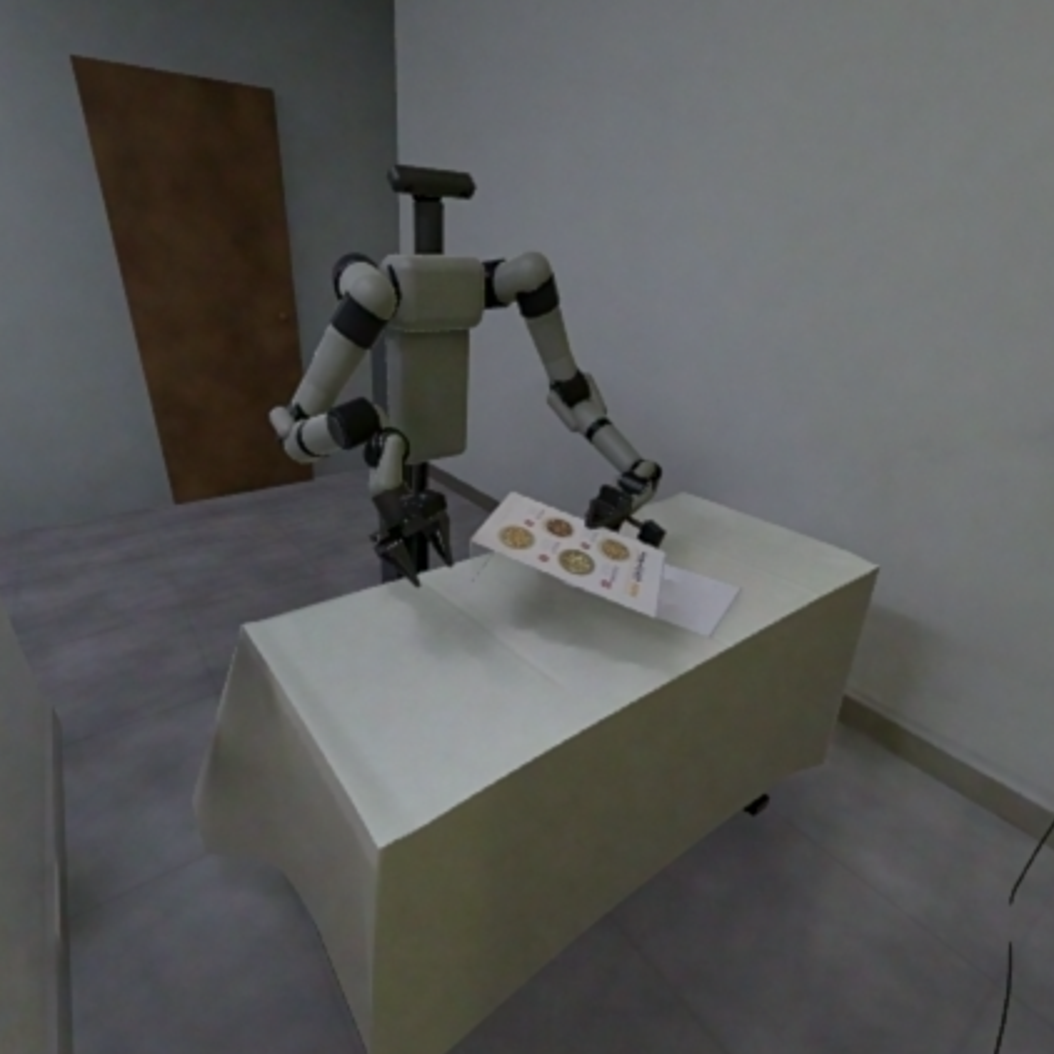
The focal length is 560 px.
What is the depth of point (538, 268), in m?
1.096
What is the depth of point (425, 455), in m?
1.244
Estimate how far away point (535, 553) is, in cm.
87.6
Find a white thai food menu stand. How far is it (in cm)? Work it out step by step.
Pixel: (598, 570)
Endpoints: (477, 533), (663, 571)
Size in the image = sqrt((663 - 477)^2 + (571 - 533)^2) = 190 px
Real size ≈ 31.6 cm
Distance from the camera = focal length * real size / size in the image = 560 * 31.6 / 190 = 93.1 cm
